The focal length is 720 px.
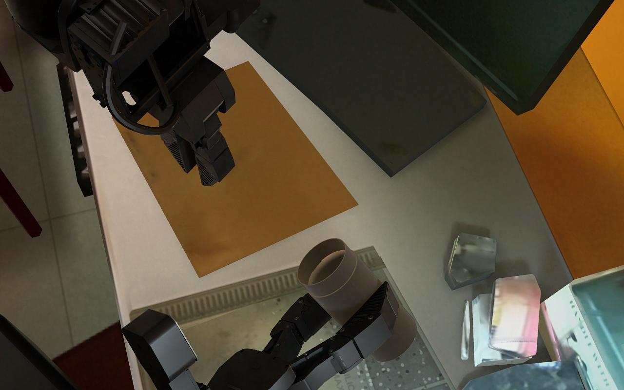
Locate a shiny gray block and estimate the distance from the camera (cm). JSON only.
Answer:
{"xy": [481, 250], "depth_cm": 80.9}

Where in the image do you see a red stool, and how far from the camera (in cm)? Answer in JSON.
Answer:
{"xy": [13, 197], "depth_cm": 138.7}

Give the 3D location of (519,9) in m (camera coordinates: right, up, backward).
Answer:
(0.216, 0.193, -0.746)

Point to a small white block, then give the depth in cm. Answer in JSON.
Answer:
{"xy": [488, 354], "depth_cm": 75.8}

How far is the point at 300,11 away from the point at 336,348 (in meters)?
0.485

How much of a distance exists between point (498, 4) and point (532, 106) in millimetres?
148

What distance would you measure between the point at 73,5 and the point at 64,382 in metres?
0.789

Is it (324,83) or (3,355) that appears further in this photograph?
(3,355)

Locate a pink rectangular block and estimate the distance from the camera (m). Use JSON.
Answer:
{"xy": [509, 324], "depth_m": 0.764}

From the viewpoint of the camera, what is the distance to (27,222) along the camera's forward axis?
1487 mm

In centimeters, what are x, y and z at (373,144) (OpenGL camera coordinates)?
(7.4, 6.1, -86.2)

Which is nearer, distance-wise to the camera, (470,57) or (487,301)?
(487,301)

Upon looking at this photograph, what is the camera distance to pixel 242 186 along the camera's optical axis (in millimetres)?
839

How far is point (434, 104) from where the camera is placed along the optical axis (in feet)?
2.933

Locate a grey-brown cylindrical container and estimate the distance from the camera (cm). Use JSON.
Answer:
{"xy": [325, 263], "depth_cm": 70.2}

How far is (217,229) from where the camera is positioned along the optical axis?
32.03 inches

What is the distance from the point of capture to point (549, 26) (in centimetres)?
72.9

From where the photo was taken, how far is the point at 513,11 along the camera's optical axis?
0.755 meters

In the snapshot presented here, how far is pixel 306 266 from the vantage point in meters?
0.691

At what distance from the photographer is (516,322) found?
76.5 centimetres

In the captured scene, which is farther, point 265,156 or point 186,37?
point 265,156

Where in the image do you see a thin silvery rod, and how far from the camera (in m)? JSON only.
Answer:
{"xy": [464, 331], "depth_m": 0.790}

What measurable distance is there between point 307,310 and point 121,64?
0.991 feet
